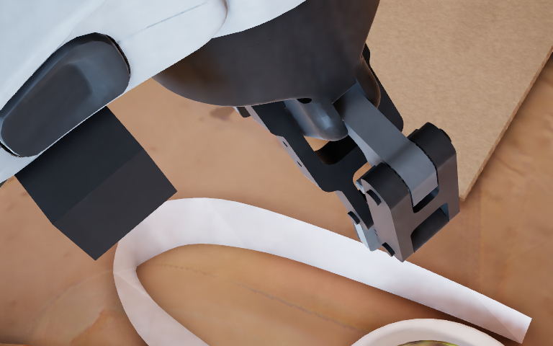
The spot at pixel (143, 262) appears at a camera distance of five hundred ten millimetres.
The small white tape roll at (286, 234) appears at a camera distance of five hundred three millimetres.
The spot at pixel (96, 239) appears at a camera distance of two hundred thirty-two millimetres.
